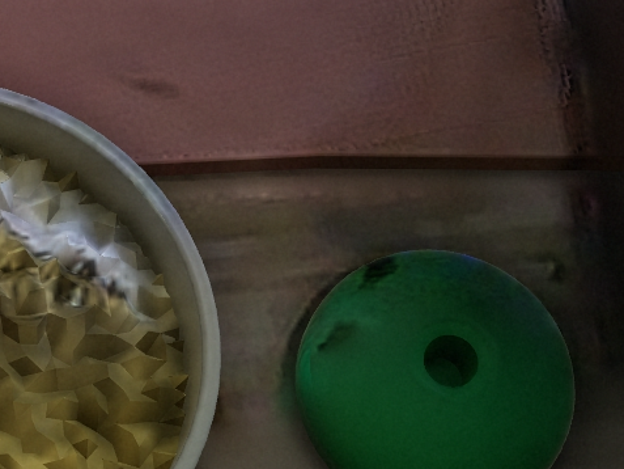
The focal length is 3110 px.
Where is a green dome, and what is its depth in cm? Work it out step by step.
Pixel: (471, 432)
Edges: (295, 385), (573, 385)
Span in pixels = 573 − 295 = 278 px
Physical span ≈ 3.6 cm
Distance from the camera = focal length × physical span ÷ span in pixels = 3110 × 3.6 ÷ 278 = 40.3 cm
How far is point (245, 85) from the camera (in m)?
0.416
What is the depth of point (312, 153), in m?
0.414
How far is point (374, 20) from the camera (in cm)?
42.3
